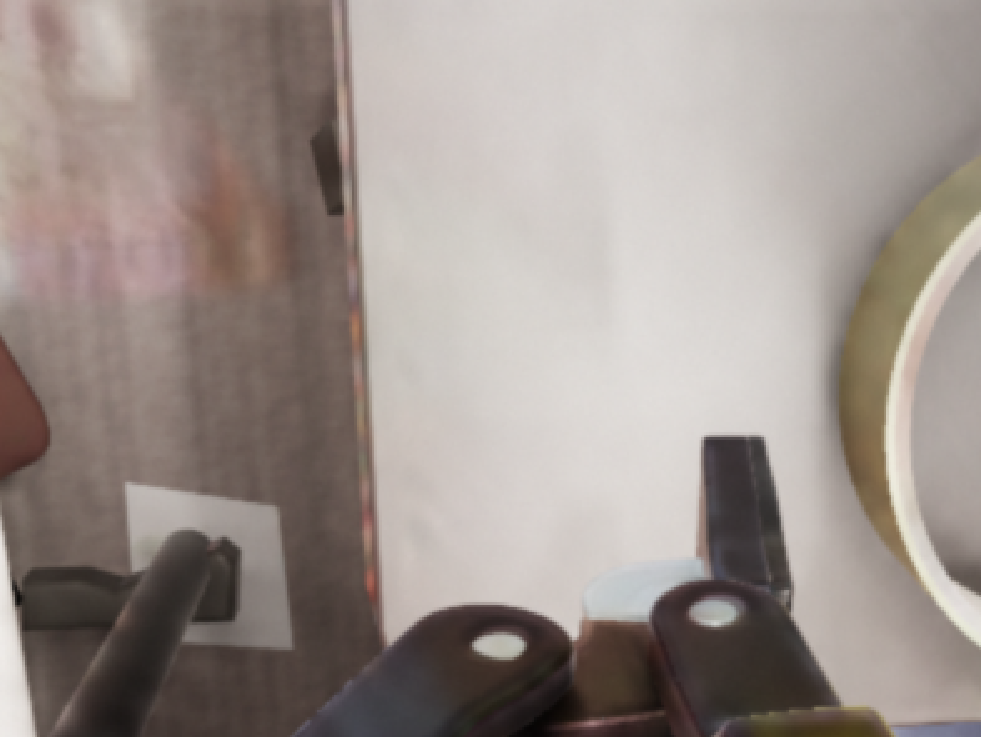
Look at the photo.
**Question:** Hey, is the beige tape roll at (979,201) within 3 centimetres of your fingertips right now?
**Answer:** No

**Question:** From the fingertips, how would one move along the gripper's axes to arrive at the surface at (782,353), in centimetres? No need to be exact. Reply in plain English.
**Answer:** 1 centimetre to the left, 0 centimetres up and 6 centimetres forward, gripper frame.

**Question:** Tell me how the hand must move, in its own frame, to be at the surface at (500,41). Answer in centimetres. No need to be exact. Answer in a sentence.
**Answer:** In the end effector's frame, the offset from the fingertips to the surface at (500,41) is 5 centimetres to the left, 5 centimetres up and 6 centimetres forward.

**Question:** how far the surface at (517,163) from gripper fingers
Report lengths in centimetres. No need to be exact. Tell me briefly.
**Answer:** Roughly 8 centimetres.

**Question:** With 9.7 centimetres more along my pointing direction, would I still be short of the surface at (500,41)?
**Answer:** No

